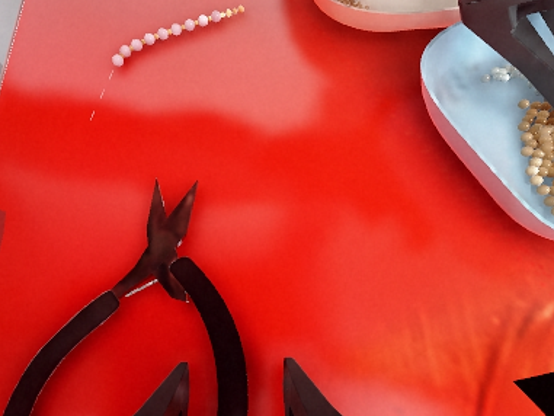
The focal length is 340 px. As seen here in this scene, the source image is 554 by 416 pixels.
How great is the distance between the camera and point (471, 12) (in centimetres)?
14.0

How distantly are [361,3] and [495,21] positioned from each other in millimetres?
104

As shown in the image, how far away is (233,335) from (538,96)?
8.01 inches

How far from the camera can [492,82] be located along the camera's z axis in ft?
0.660

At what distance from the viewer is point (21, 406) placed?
0.107m

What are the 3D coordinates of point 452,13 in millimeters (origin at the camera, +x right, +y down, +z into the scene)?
(93, -105, 195)

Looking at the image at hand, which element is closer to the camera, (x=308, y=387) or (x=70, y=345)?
(x=308, y=387)

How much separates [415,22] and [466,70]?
3.9cm

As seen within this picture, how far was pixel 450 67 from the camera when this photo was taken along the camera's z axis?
0.640 ft

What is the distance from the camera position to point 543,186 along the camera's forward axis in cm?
16.9

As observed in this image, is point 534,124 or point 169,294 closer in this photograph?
point 169,294

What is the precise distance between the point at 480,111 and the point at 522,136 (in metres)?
0.023

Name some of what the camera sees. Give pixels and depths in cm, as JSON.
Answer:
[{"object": "black pliers", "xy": [224, 336], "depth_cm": 12.4}, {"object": "bead strand", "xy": [178, 29], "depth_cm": 19.5}, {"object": "blue dish", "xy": [452, 96], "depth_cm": 19.4}]

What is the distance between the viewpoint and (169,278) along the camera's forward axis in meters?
0.133

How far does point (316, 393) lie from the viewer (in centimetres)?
9.1

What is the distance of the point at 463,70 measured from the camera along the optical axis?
0.656ft

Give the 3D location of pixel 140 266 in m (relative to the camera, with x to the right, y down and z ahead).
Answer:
(-0.057, 0.024, 0.134)

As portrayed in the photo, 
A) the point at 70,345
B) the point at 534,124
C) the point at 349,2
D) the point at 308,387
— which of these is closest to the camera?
the point at 308,387
